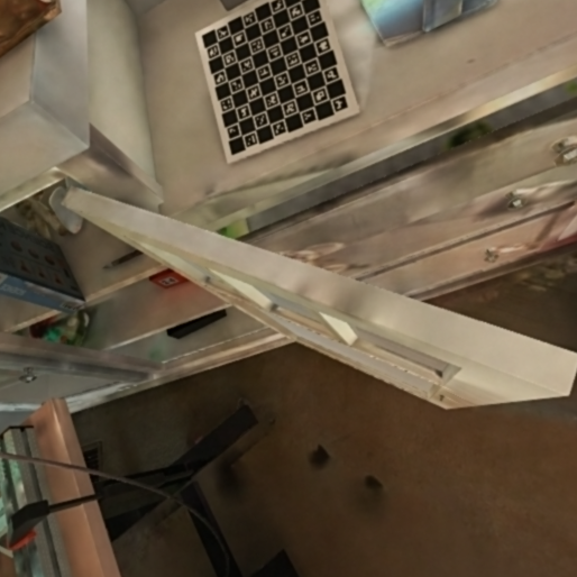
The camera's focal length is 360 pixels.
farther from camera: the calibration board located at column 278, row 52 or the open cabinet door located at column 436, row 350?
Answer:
the calibration board
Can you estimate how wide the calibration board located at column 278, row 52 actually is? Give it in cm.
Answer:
17.6 cm
